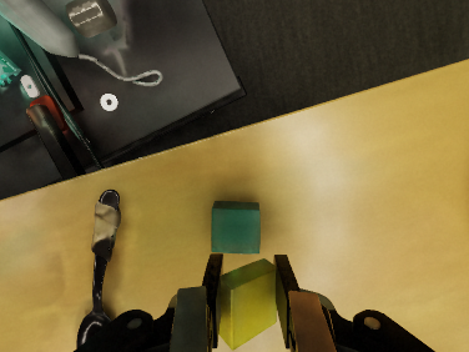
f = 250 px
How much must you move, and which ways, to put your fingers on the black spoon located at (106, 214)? 4.3 inches left, then 0.3 inches up, then 2.6 inches forward
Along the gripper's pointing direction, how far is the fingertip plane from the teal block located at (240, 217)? about 1.8 inches
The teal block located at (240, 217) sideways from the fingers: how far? 0.2 inches left
